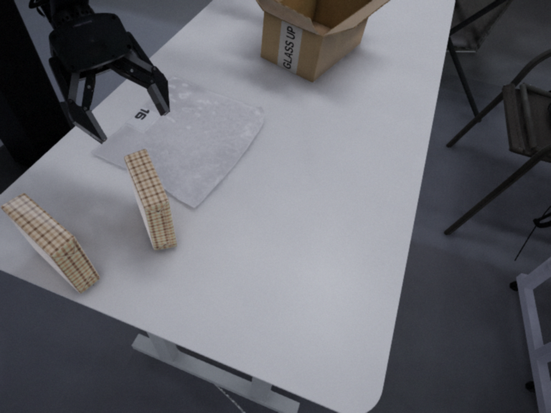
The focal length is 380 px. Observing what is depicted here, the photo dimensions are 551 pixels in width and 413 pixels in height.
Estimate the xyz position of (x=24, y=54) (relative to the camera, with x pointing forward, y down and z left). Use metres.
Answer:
(1.062, -0.419, 0.693)

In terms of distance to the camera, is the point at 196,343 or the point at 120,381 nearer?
the point at 196,343

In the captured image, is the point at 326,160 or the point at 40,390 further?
the point at 40,390

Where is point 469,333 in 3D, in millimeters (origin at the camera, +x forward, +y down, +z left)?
(1331, 441, -672)

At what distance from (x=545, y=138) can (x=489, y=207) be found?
41.4 cm

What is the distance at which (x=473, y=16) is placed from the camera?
5.606 ft

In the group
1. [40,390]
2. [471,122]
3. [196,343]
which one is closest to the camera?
[196,343]

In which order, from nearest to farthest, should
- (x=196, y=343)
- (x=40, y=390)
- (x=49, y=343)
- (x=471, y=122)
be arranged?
(x=196, y=343) < (x=40, y=390) < (x=49, y=343) < (x=471, y=122)

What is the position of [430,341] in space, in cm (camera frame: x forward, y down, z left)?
(130.4, 45.9, -52.4)

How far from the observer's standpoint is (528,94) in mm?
1511

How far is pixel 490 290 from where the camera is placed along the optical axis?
1439 millimetres

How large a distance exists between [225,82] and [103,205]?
1.191ft

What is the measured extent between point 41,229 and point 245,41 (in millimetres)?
644

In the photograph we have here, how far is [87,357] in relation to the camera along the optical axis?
1.20 m

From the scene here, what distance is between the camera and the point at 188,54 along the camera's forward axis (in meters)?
0.84

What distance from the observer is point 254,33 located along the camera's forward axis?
915 mm

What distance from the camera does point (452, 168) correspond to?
5.974 ft

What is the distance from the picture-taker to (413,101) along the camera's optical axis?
803mm

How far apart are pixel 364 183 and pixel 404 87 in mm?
311

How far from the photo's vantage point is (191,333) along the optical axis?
18.73 inches

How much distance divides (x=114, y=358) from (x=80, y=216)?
814 millimetres

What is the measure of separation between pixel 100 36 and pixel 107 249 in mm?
274

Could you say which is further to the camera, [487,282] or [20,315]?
[487,282]
